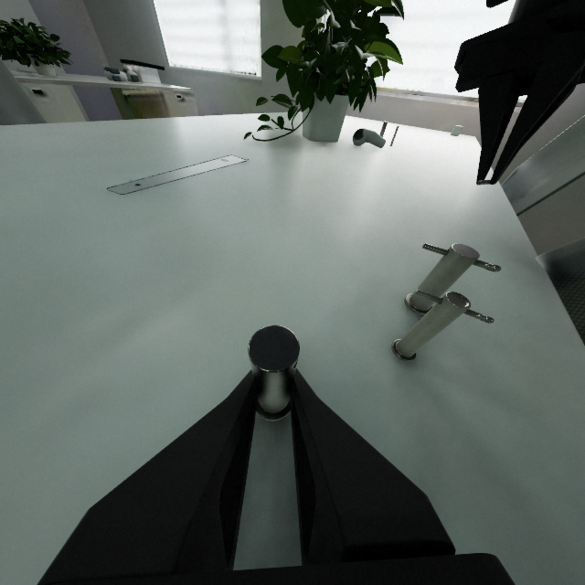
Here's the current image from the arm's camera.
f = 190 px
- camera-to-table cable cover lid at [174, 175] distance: 0.36 m
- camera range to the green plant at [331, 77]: 0.55 m
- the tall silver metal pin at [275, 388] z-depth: 0.08 m
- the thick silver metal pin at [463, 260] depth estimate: 0.14 m
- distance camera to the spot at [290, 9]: 0.46 m
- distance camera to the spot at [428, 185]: 0.46 m
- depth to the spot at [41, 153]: 0.39 m
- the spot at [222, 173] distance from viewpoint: 0.40 m
